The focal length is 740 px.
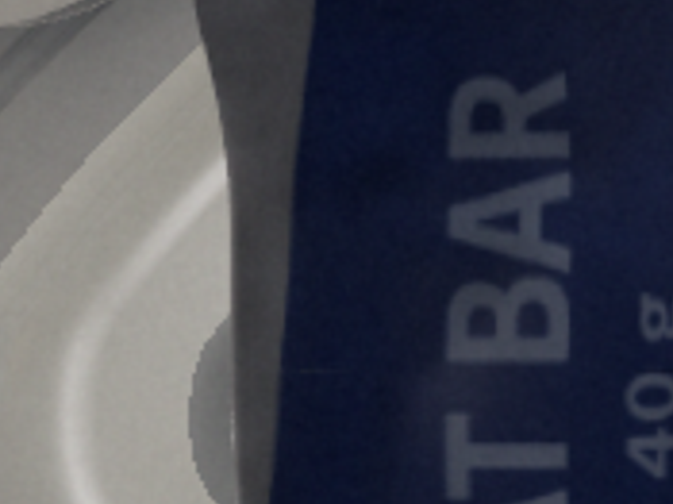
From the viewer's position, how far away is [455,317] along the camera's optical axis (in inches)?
2.24

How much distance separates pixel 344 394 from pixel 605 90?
0.032 m

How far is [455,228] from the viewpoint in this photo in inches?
2.20

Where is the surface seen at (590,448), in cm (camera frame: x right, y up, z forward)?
(2.0, -1.5, 5.6)

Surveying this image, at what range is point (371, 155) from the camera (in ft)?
0.189

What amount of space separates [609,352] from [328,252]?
2.3cm

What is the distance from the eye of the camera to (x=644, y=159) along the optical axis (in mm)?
53

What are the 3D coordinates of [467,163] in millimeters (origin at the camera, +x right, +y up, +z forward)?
(10, 7, 56)

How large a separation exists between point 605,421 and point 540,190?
0.019 meters

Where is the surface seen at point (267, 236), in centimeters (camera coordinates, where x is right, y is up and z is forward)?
(-0.5, 0.1, 6.1)

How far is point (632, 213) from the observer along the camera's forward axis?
5.3cm

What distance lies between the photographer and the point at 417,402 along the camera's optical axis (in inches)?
2.31

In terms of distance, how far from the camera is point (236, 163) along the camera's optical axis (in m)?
0.063

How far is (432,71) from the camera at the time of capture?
0.059 meters

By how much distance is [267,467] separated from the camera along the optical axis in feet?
0.211

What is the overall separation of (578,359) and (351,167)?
0.076 feet
